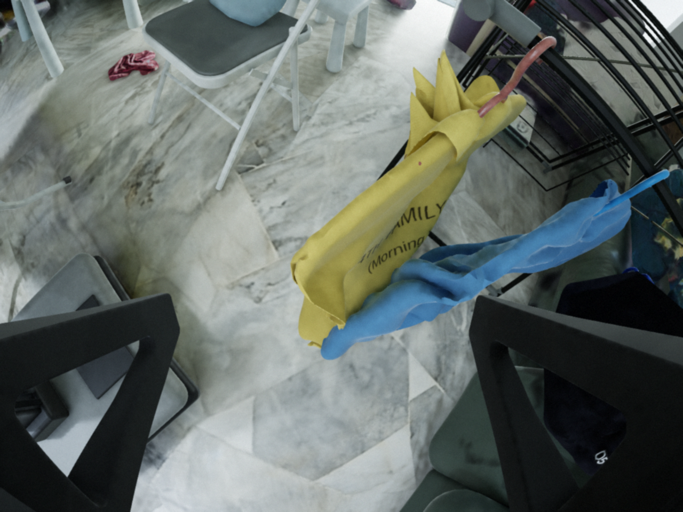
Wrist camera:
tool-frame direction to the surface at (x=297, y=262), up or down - down
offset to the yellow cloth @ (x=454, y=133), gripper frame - right: 11 cm / up: 5 cm / forward: 21 cm
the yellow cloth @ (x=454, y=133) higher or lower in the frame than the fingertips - higher
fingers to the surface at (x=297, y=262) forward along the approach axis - 18 cm
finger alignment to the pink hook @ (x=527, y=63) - right: 16 cm / up: 11 cm
